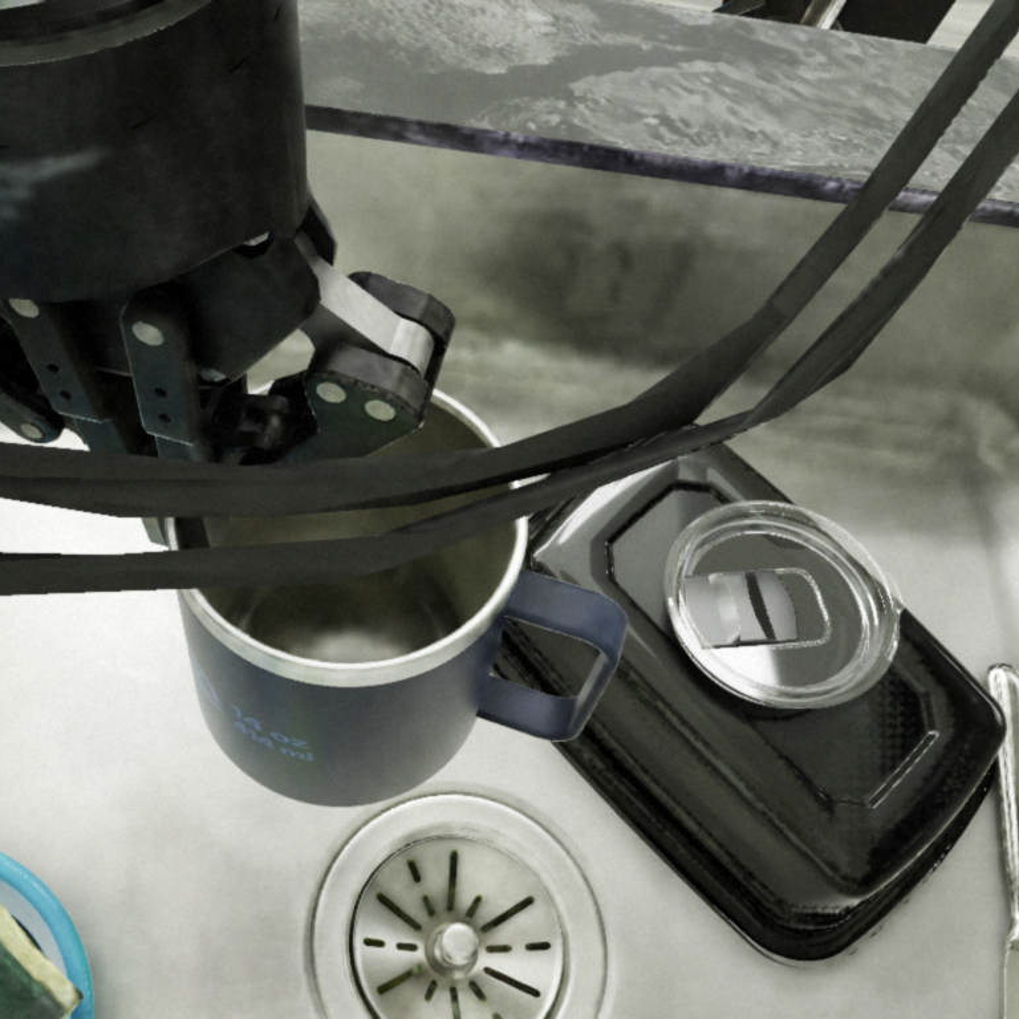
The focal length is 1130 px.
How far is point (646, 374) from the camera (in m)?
0.547
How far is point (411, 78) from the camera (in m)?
0.434
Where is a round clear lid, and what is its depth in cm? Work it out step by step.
Position in the image: (775, 614)
Opposite edges: (670, 550), (891, 661)
Apparent size = √((891 - 670)² + (661 - 550)²) = 247 px
True size ≈ 8.9 cm
Distance from the camera = focal length · true size / apparent size = 1130 · 8.9 / 247 = 40.7 cm
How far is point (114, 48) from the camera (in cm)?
14.1
